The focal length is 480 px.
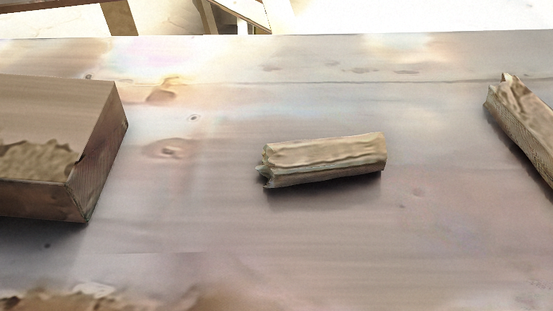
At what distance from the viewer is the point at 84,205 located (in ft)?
0.669

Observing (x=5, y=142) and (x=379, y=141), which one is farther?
(x=379, y=141)

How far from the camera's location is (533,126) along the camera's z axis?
0.230m

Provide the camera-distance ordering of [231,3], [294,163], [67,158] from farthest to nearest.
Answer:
[231,3] → [294,163] → [67,158]

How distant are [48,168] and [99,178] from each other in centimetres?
2.8

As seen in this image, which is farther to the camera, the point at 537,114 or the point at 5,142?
the point at 537,114

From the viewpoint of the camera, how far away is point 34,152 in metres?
0.195

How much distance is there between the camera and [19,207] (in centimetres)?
20.4

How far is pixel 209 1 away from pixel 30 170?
40.8 centimetres

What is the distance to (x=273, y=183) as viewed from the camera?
0.721 feet

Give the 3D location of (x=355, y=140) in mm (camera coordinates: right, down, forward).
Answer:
(37, -7, 225)

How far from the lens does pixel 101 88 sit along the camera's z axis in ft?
0.710

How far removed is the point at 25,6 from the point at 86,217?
45.4 centimetres

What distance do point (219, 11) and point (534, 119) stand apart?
1.187 meters

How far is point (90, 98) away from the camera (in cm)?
21.3

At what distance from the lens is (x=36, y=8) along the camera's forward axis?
56.3 centimetres

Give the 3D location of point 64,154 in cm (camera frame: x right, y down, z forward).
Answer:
(-8.6, 0.0, 19.4)
